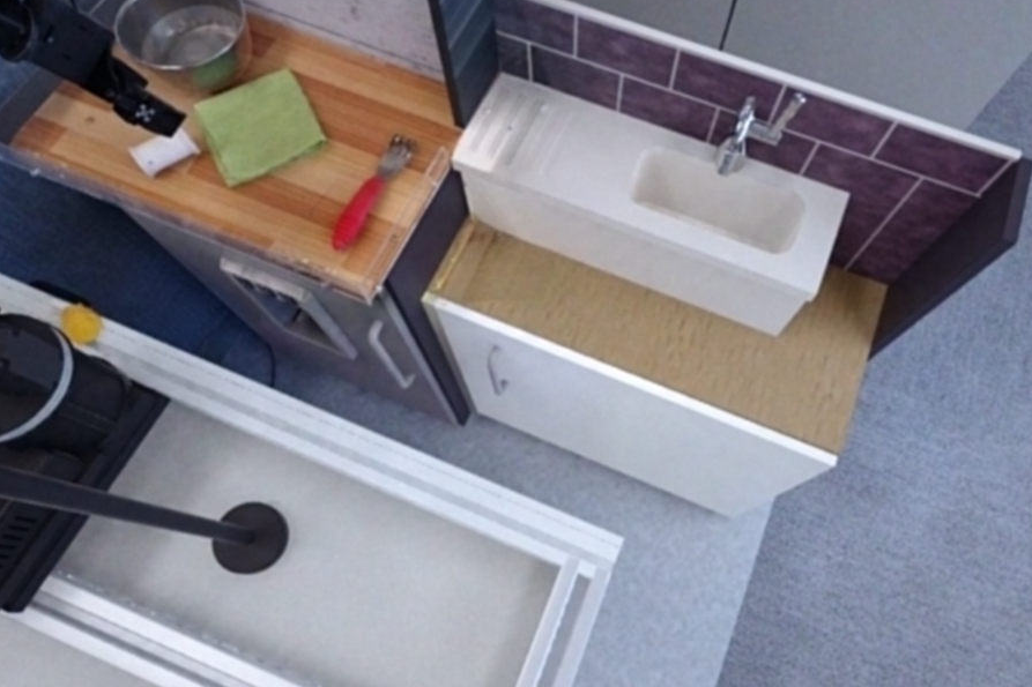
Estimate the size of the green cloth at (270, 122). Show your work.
Actual size ≈ 10.5 cm
Edges: (209, 147), (310, 106)
Size in pixels = √((310 − 209)² + (147 − 106)²) = 109 px
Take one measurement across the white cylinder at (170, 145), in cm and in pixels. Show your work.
Actual size ≈ 5.2 cm
Edges: (137, 163), (189, 136)
Size in pixels = √((189 − 137)² + (163 − 136)²) = 59 px
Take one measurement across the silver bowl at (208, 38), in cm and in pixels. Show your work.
Actual size ≈ 11.9 cm
Edges: (121, 47), (247, 22)
Size in pixels = √((247 − 121)² + (47 − 22)²) = 128 px
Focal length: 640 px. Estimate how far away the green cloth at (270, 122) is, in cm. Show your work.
Depth = focal length × actual size ÷ size in pixels = 640 × 10.5 ÷ 109 = 61.7 cm
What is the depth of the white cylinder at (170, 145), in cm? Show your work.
Depth = focal length × actual size ÷ size in pixels = 640 × 5.2 ÷ 59 = 56.4 cm
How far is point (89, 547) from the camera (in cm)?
54.8
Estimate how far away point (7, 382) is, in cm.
41.5
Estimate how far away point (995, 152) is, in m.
0.529
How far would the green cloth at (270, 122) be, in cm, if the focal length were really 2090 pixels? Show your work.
Depth = focal length × actual size ÷ size in pixels = 2090 × 10.5 ÷ 109 = 201.3 cm
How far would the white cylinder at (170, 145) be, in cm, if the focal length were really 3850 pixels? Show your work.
Depth = focal length × actual size ÷ size in pixels = 3850 × 5.2 ÷ 59 = 339.3 cm
